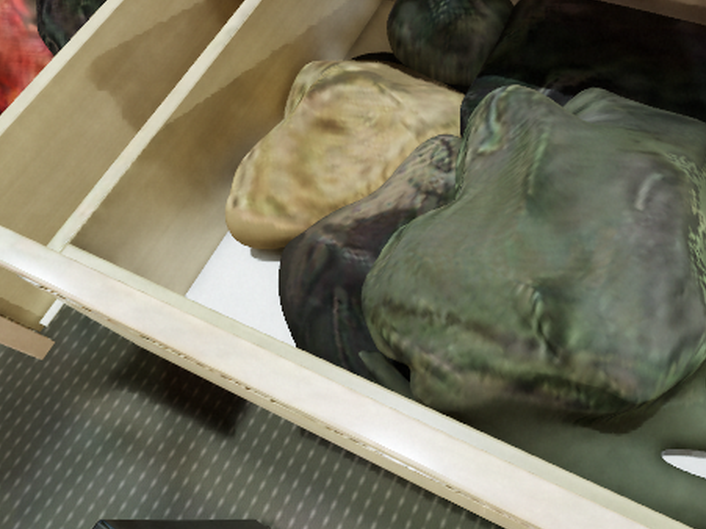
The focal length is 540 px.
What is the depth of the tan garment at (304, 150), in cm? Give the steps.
Physical size ≈ 21.0 cm
Edges: (227, 200), (423, 75)
Apparent size = √((423 − 227)² + (200 − 75)²) = 232 px
Distance = focal length × physical size ÷ apparent size = 540 × 21.0 ÷ 232 = 48.9 cm
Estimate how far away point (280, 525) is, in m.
0.914
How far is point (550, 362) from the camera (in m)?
0.263
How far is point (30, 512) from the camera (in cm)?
95.2
